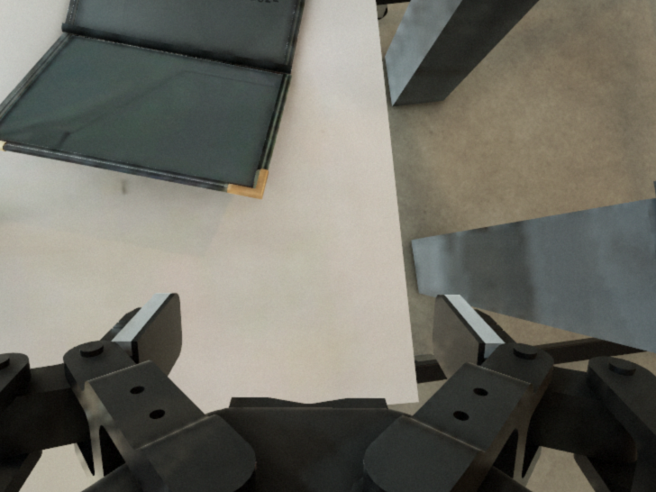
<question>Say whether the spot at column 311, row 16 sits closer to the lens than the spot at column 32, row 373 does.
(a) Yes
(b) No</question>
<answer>b</answer>
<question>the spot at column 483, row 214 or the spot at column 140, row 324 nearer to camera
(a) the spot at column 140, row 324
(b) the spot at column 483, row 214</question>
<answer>a</answer>
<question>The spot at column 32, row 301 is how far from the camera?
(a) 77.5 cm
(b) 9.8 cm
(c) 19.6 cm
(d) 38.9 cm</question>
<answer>d</answer>
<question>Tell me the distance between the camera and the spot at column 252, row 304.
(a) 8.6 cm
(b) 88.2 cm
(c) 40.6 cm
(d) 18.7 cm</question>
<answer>c</answer>
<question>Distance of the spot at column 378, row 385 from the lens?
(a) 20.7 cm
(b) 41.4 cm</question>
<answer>b</answer>
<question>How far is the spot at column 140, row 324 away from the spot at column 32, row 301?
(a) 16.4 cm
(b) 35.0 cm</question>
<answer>b</answer>
